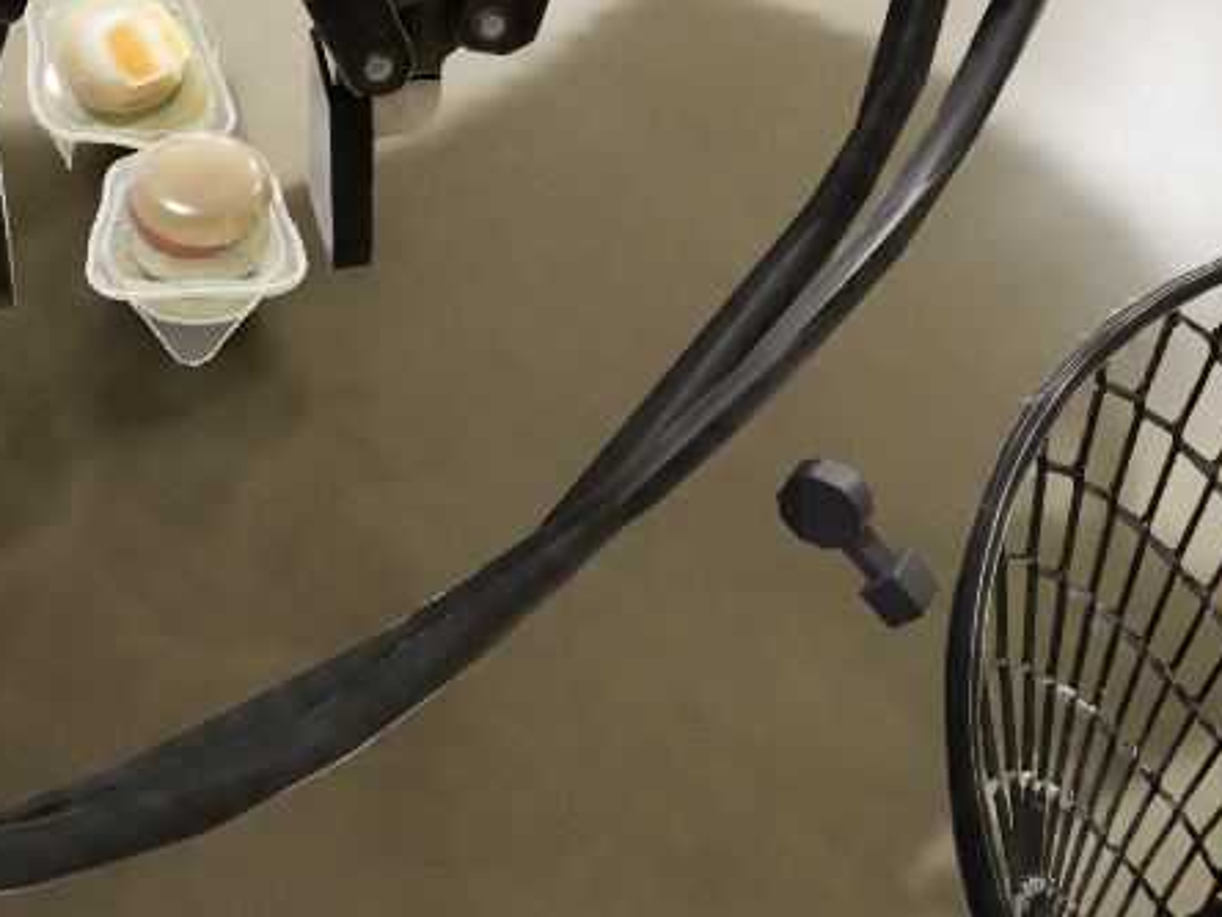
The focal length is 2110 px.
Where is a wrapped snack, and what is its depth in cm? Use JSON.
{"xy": [196, 246], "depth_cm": 35.1}
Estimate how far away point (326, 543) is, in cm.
33.4
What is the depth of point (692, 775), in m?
0.304
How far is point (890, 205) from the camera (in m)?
0.230
